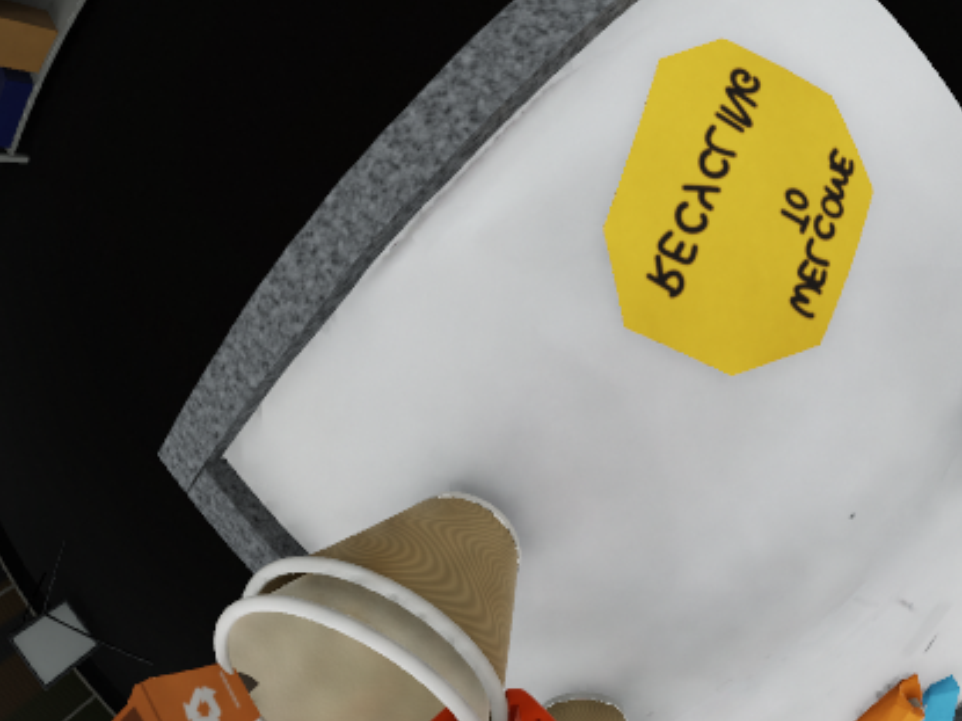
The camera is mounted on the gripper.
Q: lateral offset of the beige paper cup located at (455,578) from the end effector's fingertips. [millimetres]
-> 3 millimeters to the right
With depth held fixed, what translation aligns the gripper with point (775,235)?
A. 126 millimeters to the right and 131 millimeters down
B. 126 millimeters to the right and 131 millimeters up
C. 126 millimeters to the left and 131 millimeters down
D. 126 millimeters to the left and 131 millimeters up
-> B
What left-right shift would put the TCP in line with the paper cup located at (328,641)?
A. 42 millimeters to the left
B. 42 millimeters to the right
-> A
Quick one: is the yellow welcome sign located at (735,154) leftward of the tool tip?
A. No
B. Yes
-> A
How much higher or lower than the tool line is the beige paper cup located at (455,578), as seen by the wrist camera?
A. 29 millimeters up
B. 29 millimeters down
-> A
